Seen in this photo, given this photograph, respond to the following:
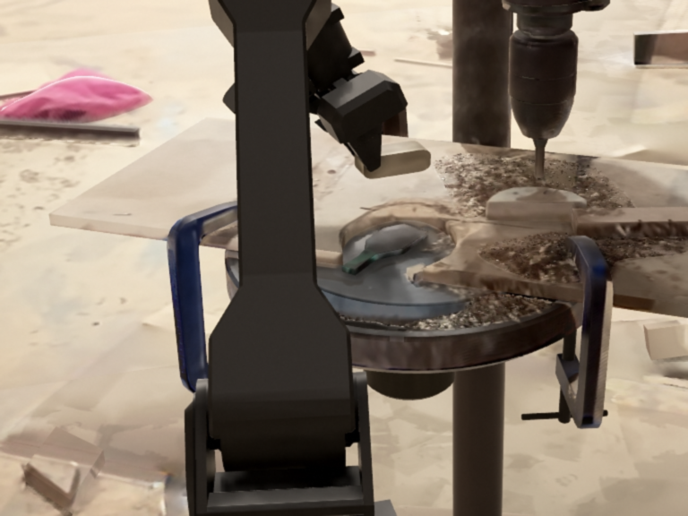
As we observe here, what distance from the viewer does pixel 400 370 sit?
888 mm

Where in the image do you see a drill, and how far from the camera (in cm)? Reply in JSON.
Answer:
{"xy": [532, 97], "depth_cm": 93.1}

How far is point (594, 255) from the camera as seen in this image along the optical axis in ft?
2.955

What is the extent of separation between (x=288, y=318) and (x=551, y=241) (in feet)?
1.465

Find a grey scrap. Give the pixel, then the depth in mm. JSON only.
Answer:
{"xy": [396, 240], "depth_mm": 1001}

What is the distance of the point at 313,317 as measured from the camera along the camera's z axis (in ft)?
1.869

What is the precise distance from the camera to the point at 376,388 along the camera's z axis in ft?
3.422

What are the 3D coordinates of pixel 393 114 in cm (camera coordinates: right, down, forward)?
(3.8, -11.0, 90.1)

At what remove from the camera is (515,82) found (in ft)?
3.075

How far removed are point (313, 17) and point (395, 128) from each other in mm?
743

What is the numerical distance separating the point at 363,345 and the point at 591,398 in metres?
0.187

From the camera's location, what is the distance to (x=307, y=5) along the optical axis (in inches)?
24.56

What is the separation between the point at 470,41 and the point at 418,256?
26.4 cm

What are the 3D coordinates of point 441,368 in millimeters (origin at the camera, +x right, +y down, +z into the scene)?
(73, 84, 886)

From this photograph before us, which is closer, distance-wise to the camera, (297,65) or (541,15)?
(297,65)

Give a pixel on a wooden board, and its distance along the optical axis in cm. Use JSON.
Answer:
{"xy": [556, 209], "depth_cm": 100.5}

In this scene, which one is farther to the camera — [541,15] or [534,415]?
[534,415]

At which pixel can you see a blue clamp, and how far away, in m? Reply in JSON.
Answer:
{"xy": [185, 296], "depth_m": 1.005}

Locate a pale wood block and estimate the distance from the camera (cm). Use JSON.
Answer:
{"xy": [399, 152], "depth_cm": 101.1}

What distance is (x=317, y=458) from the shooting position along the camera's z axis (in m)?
0.559

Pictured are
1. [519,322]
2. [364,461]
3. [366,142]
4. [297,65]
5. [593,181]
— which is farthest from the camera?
[593,181]

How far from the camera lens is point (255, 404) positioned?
1.803 ft
